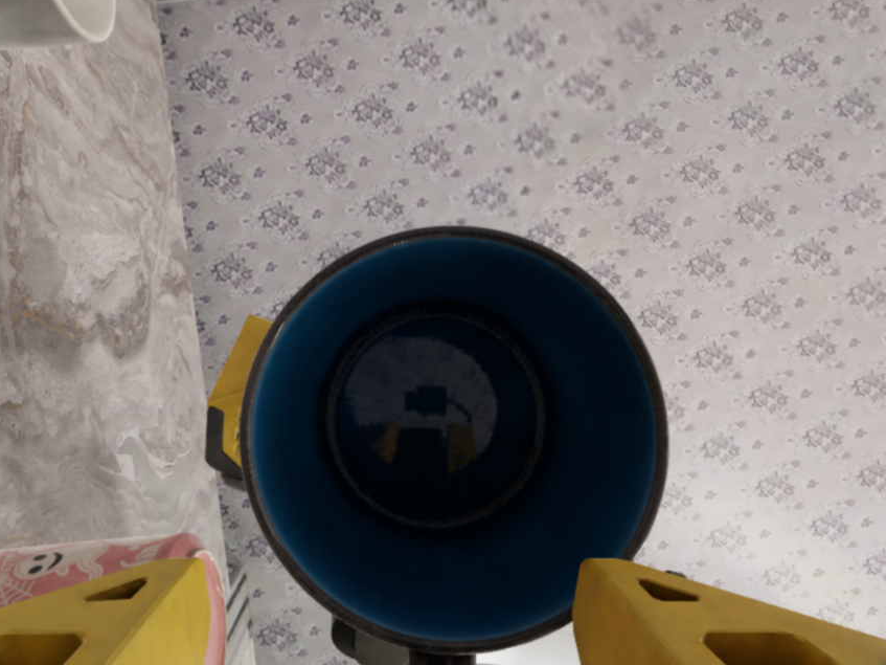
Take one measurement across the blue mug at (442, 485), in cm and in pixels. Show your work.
True size ≈ 8.8 cm
Endpoints: (296, 582), (648, 350)
Apparent size = sqrt((648 - 296)^2 + (582 - 350)^2) = 422 px
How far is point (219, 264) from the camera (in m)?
0.792
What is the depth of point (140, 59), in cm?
62.8
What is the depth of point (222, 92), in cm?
77.9
